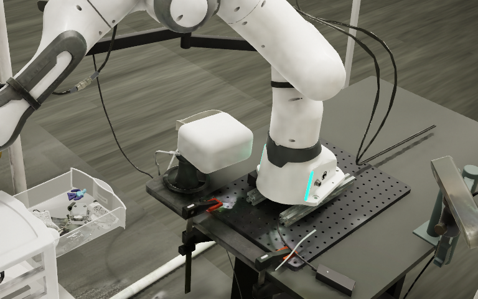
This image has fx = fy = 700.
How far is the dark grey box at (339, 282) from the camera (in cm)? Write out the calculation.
Physical span ≈ 8.4 cm
Endpoints: (316, 271), (353, 289)
Span in the image = sqrt((353 - 316)^2 + (289 - 271)^2) = 41 px
Depth = focal length * physical span / span in the image = 700 * 8.4 / 41 = 143.4 cm
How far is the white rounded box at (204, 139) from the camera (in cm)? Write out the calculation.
Physical span ≈ 17.7 cm
Endpoints: (178, 133), (251, 151)
Span in the image = sqrt((251 - 178)^2 + (151 - 133)^2) = 75 px
Depth = focal length * physical span / span in the image = 700 * 17.7 / 75 = 165.2 cm
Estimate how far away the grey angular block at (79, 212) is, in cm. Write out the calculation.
Physical span ≈ 3.6 cm
Endpoints: (70, 212), (89, 212)
Span in the image = 89 - 70 = 19 px
Depth = focal length * physical span / span in the image = 700 * 3.6 / 19 = 132.6 cm
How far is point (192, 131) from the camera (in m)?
1.616
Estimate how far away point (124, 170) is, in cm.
298.9
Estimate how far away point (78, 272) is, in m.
2.459
